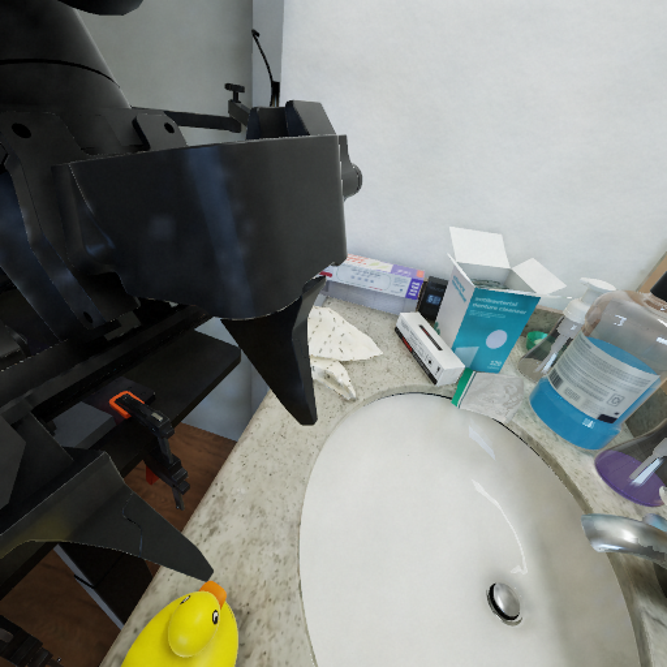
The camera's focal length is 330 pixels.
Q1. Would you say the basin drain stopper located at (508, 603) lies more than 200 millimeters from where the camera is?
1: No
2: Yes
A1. 2

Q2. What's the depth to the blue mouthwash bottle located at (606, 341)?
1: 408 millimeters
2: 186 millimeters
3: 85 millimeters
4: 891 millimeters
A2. 1

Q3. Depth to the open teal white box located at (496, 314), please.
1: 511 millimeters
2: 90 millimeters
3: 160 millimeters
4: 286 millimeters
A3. 1

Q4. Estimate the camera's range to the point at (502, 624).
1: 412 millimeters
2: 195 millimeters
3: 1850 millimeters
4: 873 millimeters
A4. 1

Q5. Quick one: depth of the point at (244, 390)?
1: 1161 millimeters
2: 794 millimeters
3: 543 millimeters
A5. 1

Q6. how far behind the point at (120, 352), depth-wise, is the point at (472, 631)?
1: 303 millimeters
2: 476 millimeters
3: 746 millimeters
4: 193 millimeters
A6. 1

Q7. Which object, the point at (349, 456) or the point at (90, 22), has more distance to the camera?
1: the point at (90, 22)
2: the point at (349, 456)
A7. 1

